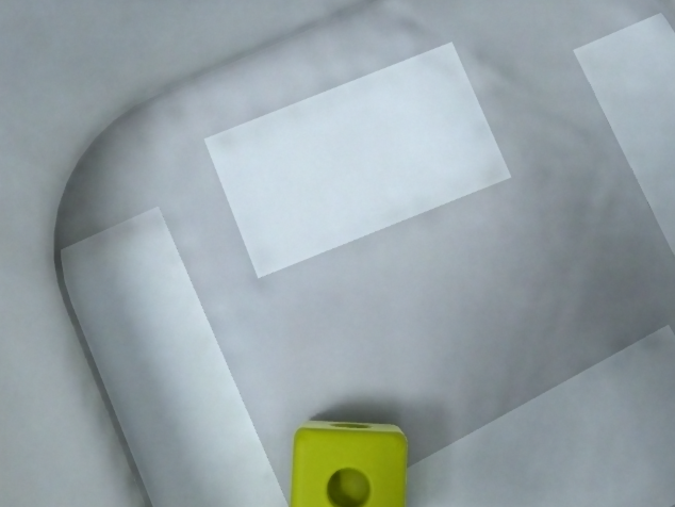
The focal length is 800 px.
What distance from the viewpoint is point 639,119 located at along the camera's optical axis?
27.4 cm

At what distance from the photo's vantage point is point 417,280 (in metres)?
0.268

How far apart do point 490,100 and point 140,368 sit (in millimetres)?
149

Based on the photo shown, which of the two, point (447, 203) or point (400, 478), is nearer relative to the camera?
point (400, 478)

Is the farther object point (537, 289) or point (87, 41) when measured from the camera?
point (537, 289)

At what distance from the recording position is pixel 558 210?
0.888ft

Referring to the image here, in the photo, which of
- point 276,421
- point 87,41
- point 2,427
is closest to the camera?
point 2,427

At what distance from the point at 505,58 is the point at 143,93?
0.124 meters

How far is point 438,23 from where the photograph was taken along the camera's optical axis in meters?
0.280

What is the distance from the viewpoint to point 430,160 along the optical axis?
0.273 metres

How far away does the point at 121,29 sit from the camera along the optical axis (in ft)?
0.755

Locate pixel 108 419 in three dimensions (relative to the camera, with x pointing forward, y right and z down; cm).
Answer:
(26.1, -7.5, 5.4)

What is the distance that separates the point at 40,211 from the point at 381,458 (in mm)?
134

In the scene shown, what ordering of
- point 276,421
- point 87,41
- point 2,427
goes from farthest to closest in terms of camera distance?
point 276,421 > point 87,41 > point 2,427

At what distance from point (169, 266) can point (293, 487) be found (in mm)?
86

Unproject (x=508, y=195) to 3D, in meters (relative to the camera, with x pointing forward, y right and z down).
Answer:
(0.271, 0.058, -0.020)

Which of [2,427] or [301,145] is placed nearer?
[2,427]

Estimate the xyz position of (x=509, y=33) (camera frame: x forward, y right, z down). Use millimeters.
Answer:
(279, 60, -76)

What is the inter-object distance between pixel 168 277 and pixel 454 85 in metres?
0.117

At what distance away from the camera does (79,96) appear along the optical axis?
0.814 ft

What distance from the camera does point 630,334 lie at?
10.43 inches

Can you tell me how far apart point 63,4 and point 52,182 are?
7.4 cm

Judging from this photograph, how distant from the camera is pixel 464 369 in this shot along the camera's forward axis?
264 mm
